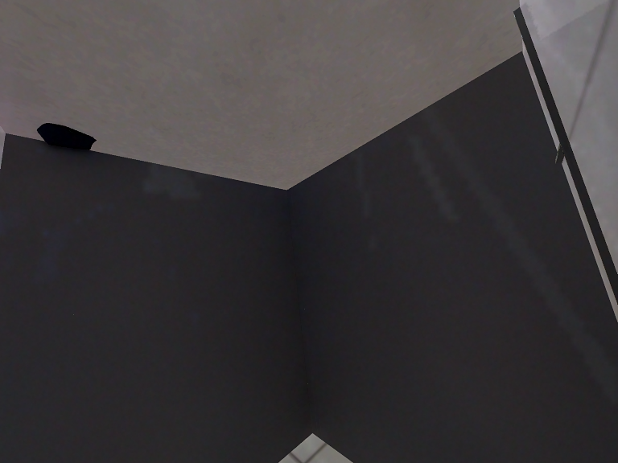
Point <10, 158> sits 345 mm from the camera.
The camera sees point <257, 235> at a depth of 623 mm.
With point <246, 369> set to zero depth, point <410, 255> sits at -105 mm.
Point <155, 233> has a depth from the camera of 457 mm.
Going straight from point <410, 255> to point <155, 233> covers 546 mm.
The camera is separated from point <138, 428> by 379 mm.
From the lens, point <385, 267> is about 459 mm away.
